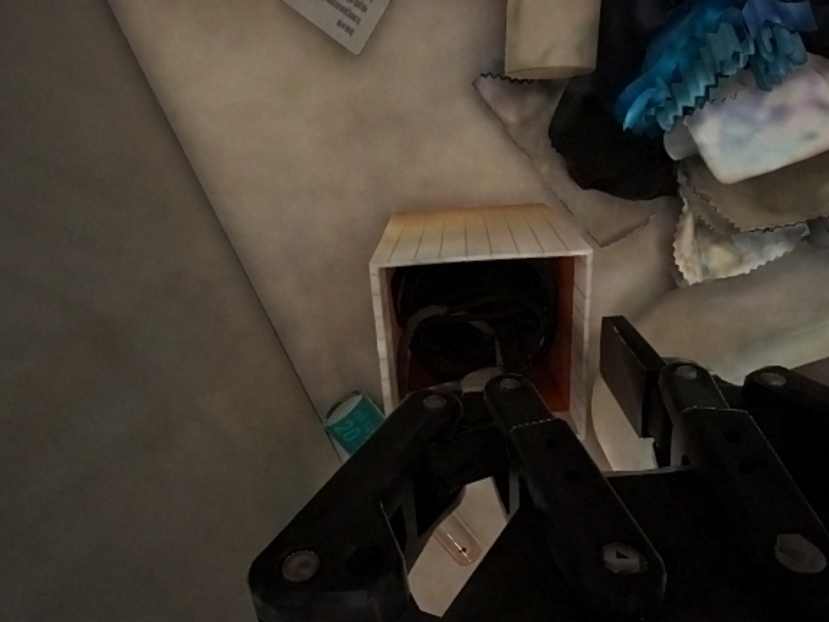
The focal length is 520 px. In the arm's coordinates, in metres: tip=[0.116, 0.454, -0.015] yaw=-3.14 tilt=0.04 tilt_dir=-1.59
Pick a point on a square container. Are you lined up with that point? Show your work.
Square container: pixel (492, 222)
Going straight down, the gripper lands at: (544, 315)
Gap right in the picture ≈ -0.019 m
Gap up in the picture ≈ 0.036 m
Picture right, in the arm's axes = (cos(yaw), sin(yaw)) = (cos(-3.14), sin(-3.14)) = (-1.000, -0.002)
Picture up, in the arm's axes = (-sin(yaw), cos(yaw)) = (0.002, -1.000)
Move = gap right × picture right + gap up × picture up = -0.019 × (-1.000, -0.002) + 0.036 × (0.002, -1.000) = (0.019, -0.036) m
New position = tip + move = (0.116, 0.454) + (0.019, -0.036) = (0.135, 0.418) m
Length of the move = √(0.019² + (-0.036)²) = 0.041 m
Lined up (within 0.02 m)? 0.041 ≥ 0.02, so no
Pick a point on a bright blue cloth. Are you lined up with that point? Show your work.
Bright blue cloth: pixel (703, 52)
Going straight down, the gripper lands at: (544, 315)
Gap right in the picture ≈ 0.040 m
Gap up in the picture ≈ 0.085 m
Picture right, in the arm's axes = (cos(yaw), sin(yaw)) = (cos(-3.14), sin(-3.14)) = (-1.000, -0.002)
Picture up, in the arm's axes = (-sin(yaw), cos(yaw)) = (0.002, -1.000)
Move = gap right × picture right + gap up × picture up = 0.040 × (-1.000, -0.002) + 0.085 × (0.002, -1.000) = (-0.040, -0.085) m
New position = tip + move = (0.116, 0.454) + (-0.040, -0.085) = (0.076, 0.369) m
Length of the move = √((-0.040)² + (-0.085)²) = 0.094 m
Lined up (within 0.02 m)? 0.094 ≥ 0.02, so no
